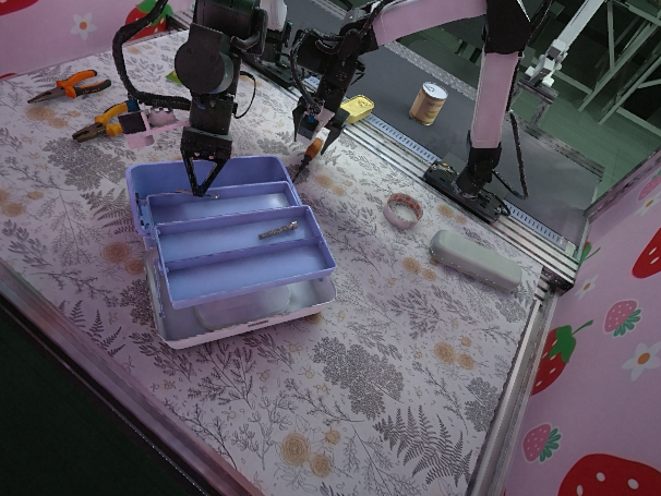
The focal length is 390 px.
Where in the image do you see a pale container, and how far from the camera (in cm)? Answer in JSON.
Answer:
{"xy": [505, 277], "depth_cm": 77.9}

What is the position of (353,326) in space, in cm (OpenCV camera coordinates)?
(4.0, 13.3, 66.5)

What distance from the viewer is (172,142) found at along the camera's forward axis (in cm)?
80.2

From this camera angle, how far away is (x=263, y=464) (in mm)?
509

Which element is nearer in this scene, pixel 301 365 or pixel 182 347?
pixel 182 347

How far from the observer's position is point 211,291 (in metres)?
0.52

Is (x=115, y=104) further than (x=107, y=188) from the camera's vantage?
Yes

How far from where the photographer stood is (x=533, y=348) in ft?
2.65

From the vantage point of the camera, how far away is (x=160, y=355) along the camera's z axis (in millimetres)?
553

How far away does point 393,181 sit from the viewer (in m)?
0.92

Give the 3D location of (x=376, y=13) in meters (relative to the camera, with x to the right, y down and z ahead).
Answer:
(0.076, -0.383, 0.642)

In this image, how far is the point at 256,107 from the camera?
0.94 m

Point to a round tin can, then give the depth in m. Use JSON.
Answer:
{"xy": [428, 112], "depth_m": 1.064}

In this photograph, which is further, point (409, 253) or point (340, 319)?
point (409, 253)

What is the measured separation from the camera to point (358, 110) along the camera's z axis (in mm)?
1007

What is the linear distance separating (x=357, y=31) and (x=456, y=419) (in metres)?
0.66

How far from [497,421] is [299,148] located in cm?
66.6

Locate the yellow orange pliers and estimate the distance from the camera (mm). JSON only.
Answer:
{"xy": [111, 111], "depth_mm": 782}

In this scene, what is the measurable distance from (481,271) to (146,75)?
0.86 metres

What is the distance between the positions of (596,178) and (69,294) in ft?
4.44
